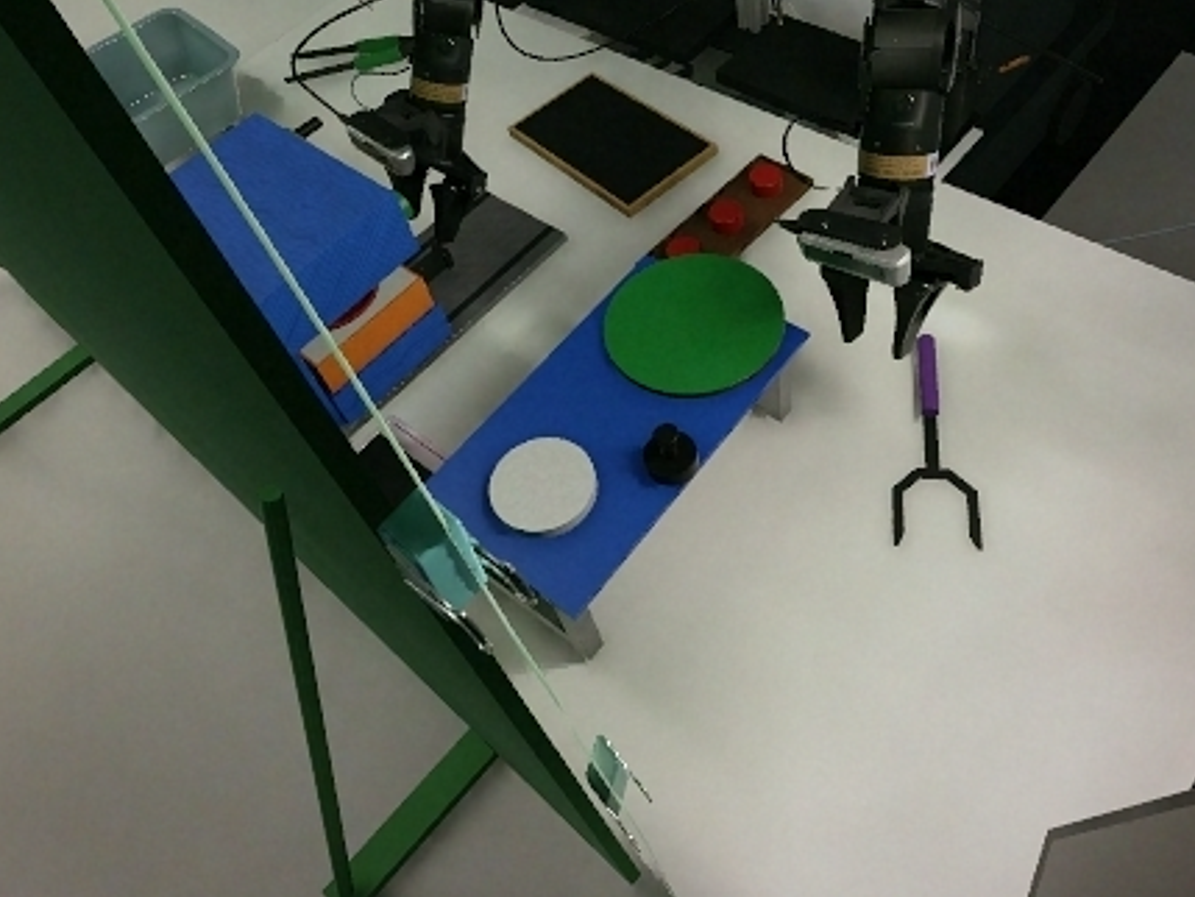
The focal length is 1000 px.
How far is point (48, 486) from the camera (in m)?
1.041
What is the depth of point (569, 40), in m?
1.373
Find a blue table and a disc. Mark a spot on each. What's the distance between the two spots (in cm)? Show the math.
Blue table: at (575, 449), depth ≈ 79.6 cm
Disc: at (720, 321), depth ≈ 85.7 cm
Offset across the image ≈ 16.0 cm
Depth offset = 85.7 - 79.6 = 6.1 cm
Total distance = sqrt(offset across the image^2 + depth offset^2) = sqrt(16.0^2 + 6.1^2) = 17.1 cm
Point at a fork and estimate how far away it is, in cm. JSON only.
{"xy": [948, 474], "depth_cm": 86.7}
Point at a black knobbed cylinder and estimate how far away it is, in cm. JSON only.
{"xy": [664, 447], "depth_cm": 75.0}
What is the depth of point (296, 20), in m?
1.529
